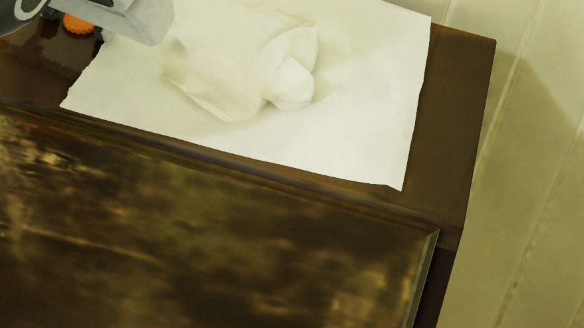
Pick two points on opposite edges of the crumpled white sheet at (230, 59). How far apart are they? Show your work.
Physical size ≈ 14.9 cm
Endpoints: (162, 44), (313, 79)
Size in the image = sqrt((313 - 162)^2 + (79 - 44)^2) = 155 px
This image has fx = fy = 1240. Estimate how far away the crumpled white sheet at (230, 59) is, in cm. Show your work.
Depth = focal length * physical size / size in the image = 1240 * 14.9 / 155 = 119.2 cm
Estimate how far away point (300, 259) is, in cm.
105.6
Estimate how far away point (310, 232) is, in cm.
105.7
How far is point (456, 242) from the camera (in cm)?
105.8
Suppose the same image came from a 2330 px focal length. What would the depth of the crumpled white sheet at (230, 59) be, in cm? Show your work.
Depth = focal length * physical size / size in the image = 2330 * 14.9 / 155 = 224.0 cm
